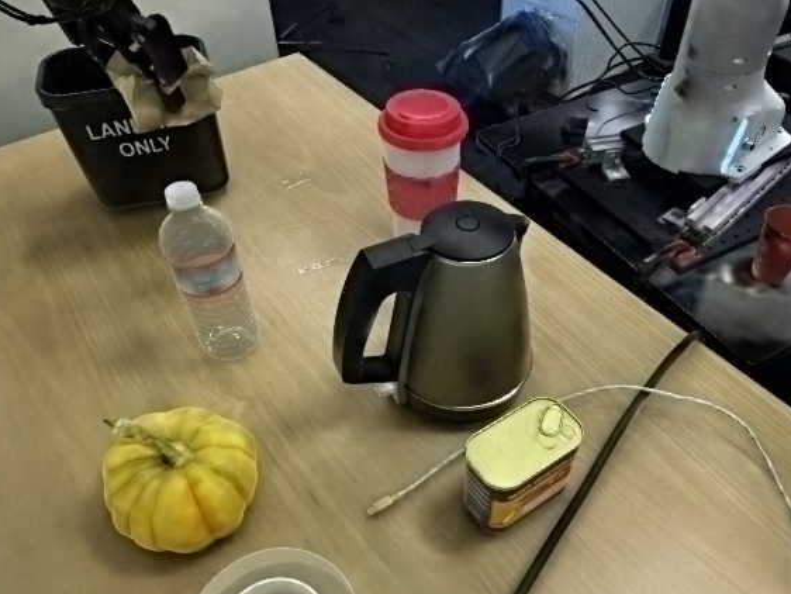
The clear water bottle at (227, 300) measures 63 millimetres across.
The yellow fruit measures 118 millimetres across.
The distance from the yellow fruit at (151, 470) to the clear water bottle at (227, 300) is 181 millimetres.
The yellow fruit and the clear water bottle at (227, 300) differ in depth, and the closer of them is the yellow fruit.
